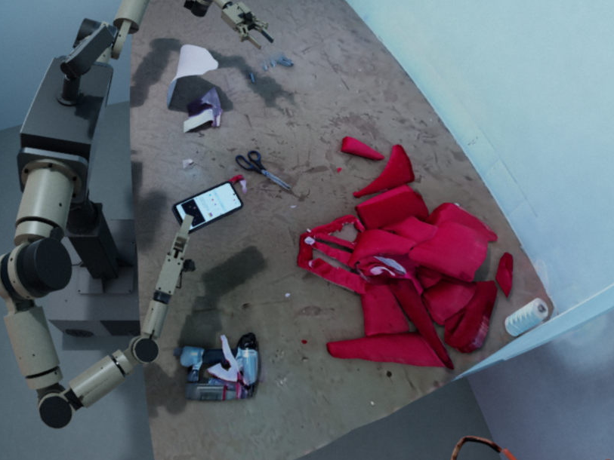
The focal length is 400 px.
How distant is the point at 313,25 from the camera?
1.91 metres

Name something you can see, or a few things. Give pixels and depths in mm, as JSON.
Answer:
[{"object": "white curved scrap", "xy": [203, 59], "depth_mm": 1285}, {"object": "red fabric offcut", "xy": [322, 270], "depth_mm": 1191}, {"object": "smartphone", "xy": [207, 201], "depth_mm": 950}, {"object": "small red wedge", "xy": [356, 148], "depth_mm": 1471}]

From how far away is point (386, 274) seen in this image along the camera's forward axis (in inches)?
48.21

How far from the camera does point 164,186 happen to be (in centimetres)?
122.6

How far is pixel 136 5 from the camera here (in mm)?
1136

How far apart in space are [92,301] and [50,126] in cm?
99.2

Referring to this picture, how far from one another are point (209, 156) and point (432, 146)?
905 millimetres

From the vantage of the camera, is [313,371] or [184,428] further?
[313,371]

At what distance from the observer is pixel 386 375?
106.7 cm

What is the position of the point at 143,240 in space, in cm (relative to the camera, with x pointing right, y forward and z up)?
(-48.1, 111.7, -3.1)

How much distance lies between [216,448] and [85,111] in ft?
2.89

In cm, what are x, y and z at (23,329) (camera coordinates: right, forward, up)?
(-59.0, 67.3, -20.6)

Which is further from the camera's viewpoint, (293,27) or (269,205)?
(293,27)

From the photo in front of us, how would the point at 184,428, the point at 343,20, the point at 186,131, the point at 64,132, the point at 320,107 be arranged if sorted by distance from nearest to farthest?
the point at 64,132
the point at 184,428
the point at 186,131
the point at 320,107
the point at 343,20

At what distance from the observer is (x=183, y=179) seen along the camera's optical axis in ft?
4.12

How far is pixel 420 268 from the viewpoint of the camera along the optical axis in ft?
4.06

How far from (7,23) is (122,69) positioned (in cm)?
84.5

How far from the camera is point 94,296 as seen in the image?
153.9 centimetres
